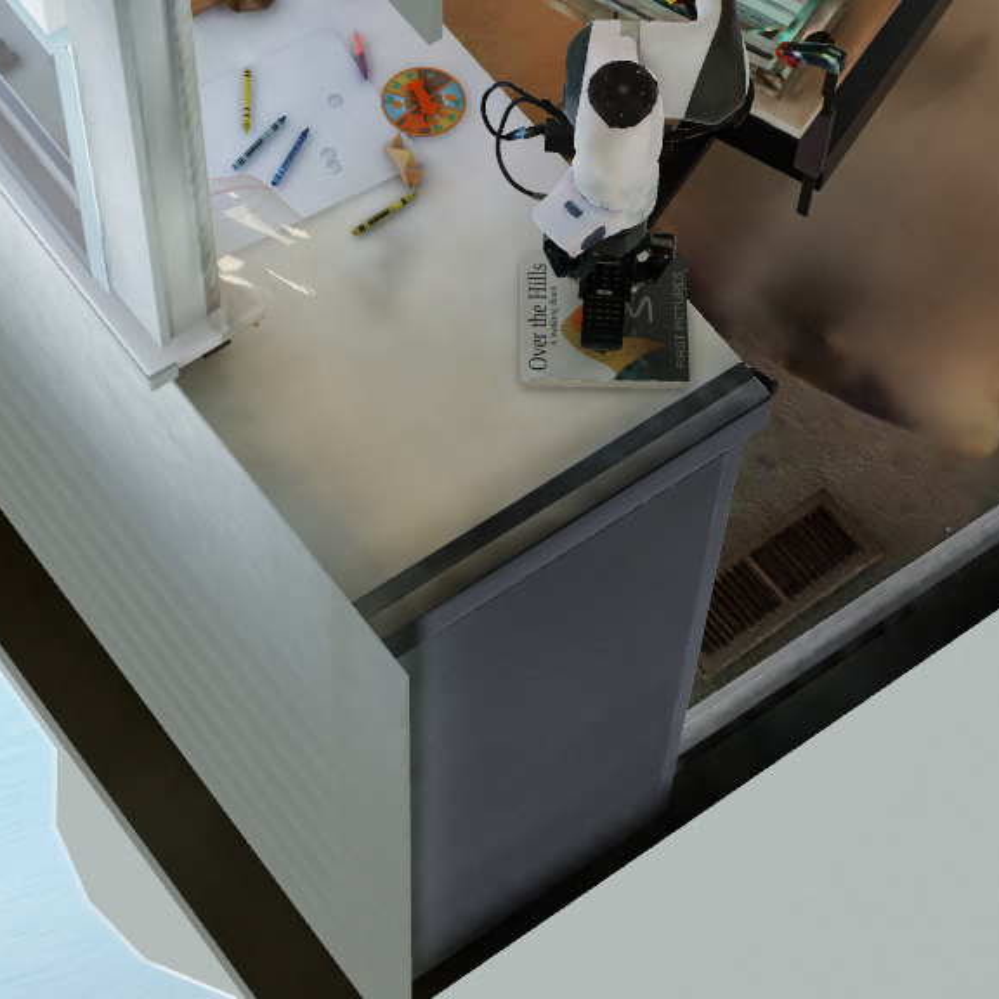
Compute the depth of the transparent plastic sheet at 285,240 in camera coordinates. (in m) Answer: about 3.25 metres
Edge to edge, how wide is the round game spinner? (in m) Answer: about 0.10 metres
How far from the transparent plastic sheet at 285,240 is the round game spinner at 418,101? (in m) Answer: about 0.26 metres
